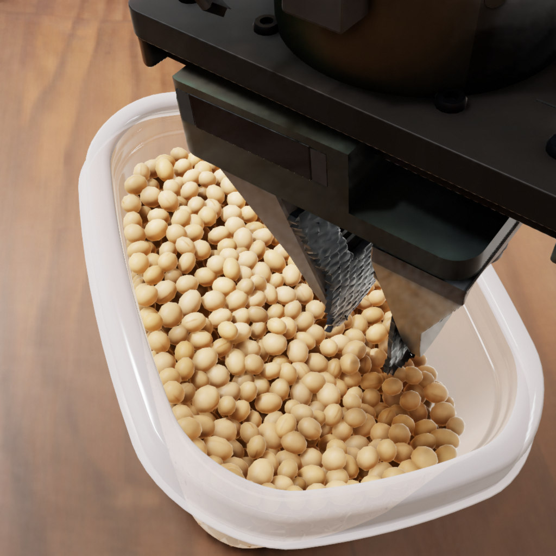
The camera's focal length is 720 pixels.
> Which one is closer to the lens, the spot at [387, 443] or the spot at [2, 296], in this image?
The spot at [387, 443] is nearer.
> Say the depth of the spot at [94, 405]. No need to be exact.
Estimated at 0.26 metres.
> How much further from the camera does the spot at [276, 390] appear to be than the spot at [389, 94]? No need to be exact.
Roughly 0.10 metres.
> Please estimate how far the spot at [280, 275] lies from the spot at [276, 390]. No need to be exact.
Just about 0.04 metres.
